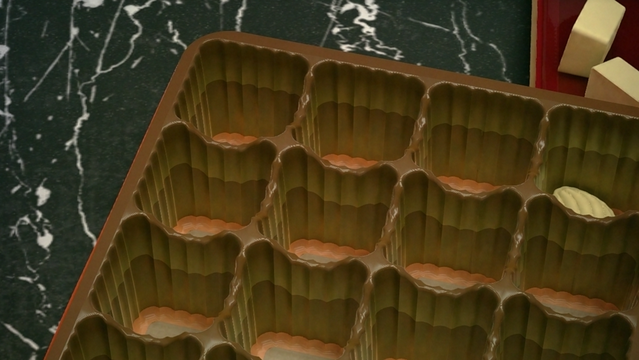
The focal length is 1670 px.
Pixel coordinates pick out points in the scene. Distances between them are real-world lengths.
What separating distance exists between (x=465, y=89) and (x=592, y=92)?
0.287 ft

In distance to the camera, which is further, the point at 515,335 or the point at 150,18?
the point at 150,18

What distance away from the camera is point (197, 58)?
0.610m

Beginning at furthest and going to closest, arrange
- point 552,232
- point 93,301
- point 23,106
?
point 23,106 → point 552,232 → point 93,301

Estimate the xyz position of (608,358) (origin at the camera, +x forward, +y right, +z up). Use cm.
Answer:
(54.8, 9.5, -5.8)

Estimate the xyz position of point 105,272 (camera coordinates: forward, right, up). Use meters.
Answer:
(0.548, -0.070, -0.030)

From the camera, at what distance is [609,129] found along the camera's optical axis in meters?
0.594

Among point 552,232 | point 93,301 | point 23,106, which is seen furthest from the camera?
point 23,106

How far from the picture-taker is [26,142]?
2.178 ft

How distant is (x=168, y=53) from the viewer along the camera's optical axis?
697 mm

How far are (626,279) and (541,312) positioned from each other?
2.08 inches

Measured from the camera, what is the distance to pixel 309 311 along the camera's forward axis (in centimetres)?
57.1

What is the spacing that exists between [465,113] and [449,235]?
47 mm

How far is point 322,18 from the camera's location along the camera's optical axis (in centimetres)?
71.1

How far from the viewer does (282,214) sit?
592 millimetres

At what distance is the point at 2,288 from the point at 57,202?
44 millimetres

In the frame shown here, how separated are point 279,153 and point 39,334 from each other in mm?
112

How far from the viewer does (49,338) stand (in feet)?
1.975

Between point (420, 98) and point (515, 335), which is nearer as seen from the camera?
point (515, 335)

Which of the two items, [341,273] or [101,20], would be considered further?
[101,20]

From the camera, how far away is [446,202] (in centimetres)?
57.9

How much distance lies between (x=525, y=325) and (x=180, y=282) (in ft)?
0.397

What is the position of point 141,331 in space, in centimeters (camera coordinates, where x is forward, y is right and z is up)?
(58.9, -6.3, -5.3)
